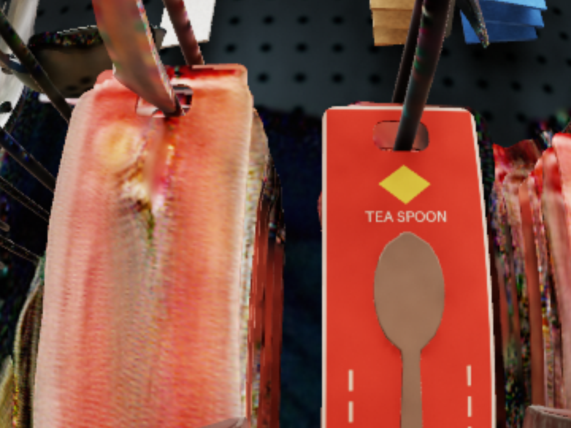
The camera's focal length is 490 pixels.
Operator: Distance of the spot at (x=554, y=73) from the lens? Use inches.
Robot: In camera coordinates, the spot at (x=554, y=73) has a depth of 14.5 inches.
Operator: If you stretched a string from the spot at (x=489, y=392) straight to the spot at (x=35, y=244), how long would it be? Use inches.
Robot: As the crow flies, the spot at (x=489, y=392) to the spot at (x=35, y=244) is 14.0 inches.
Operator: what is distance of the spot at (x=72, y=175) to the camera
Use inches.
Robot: The distance between the lens and the spot at (x=72, y=175) is 4.8 inches.
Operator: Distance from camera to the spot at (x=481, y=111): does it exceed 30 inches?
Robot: No
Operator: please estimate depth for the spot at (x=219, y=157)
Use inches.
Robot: The estimated depth of the spot at (x=219, y=157) from the camera is 4.7 inches.
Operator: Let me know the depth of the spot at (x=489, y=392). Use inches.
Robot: The camera's distance to the spot at (x=489, y=392) comes out to 4.4 inches.
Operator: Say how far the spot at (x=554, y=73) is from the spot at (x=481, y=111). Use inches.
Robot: Measured point to point, the spot at (x=554, y=73) and the spot at (x=481, y=111) are 3.4 inches apart.
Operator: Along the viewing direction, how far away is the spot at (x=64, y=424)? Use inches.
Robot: From the viewpoint of this photo, the spot at (x=64, y=424) is 4.1 inches away.
